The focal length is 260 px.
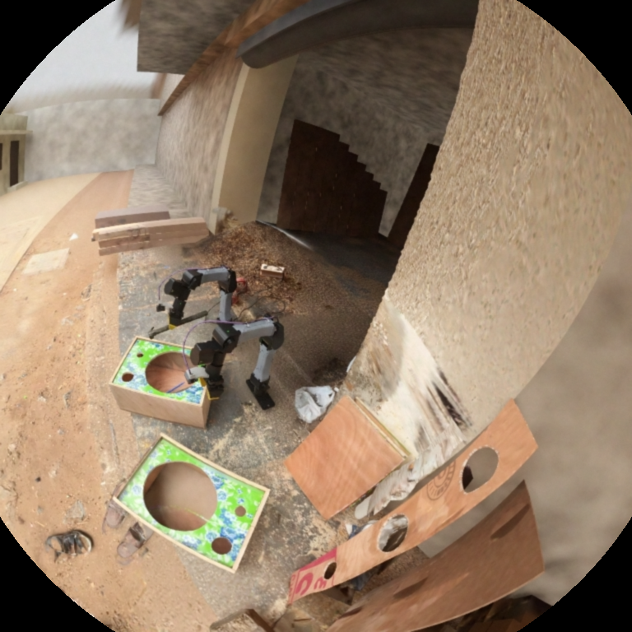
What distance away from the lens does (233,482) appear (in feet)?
2.289

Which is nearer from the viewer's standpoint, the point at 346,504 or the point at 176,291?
the point at 346,504

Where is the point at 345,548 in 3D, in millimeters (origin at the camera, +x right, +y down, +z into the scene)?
(87, 689, 542)

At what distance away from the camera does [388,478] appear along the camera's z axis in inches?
29.71

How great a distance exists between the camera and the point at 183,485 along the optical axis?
746mm

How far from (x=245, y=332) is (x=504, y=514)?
0.940m

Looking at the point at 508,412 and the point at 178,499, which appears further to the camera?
the point at 178,499

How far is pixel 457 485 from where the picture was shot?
0.424m

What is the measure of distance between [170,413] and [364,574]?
0.977 m

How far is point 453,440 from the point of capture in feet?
1.927

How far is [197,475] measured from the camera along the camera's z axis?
0.800m

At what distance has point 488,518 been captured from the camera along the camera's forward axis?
0.414 m

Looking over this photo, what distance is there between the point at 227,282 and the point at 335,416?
2.733ft

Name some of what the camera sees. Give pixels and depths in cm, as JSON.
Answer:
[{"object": "plywood panel", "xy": [516, 443], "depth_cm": 36.4}, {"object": "plain plywood board", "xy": [491, 537], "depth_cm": 32.3}, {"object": "wooden box", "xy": [159, 406], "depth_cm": 87.8}, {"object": "floral speaker box", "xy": [188, 506], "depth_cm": 68.2}]

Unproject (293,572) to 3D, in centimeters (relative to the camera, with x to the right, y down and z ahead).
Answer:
(-7.9, 89.3, 57.9)

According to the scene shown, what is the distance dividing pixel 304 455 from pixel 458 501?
64.8 cm

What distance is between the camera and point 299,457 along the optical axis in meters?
0.922
